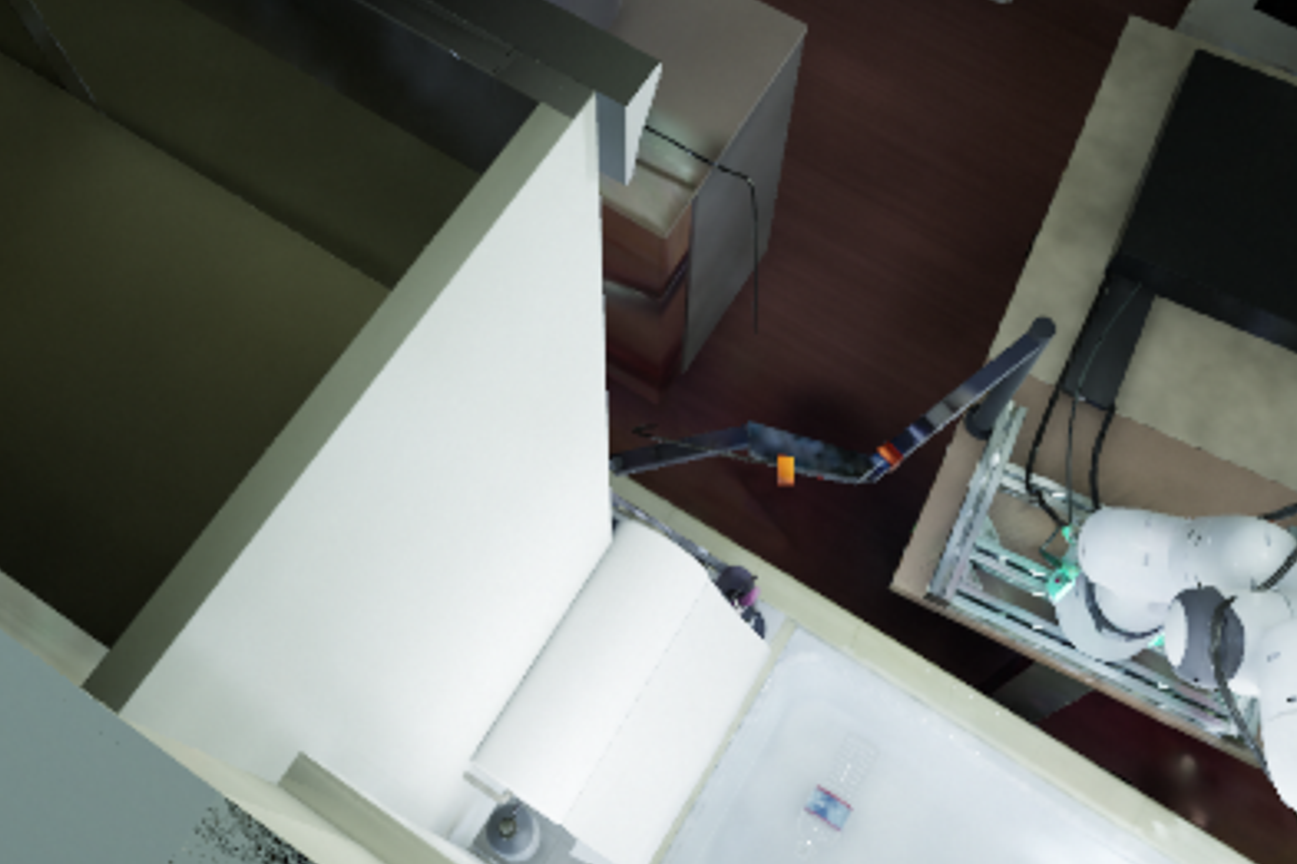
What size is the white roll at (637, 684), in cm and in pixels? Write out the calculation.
True size ≈ 27.1 cm
Endpoints: (552, 820), (707, 574)
Apparent size = √((707 − 552)² + (820 − 574)²) = 291 px
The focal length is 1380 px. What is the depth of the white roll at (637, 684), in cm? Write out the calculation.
Depth = focal length × true size / apparent size = 1380 × 27.1 / 291 = 128.5 cm
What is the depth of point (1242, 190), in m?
2.328
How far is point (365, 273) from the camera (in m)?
1.065
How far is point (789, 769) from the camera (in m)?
2.130
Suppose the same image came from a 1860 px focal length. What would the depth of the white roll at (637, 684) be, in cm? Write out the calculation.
Depth = focal length × true size / apparent size = 1860 × 27.1 / 291 = 173.2 cm
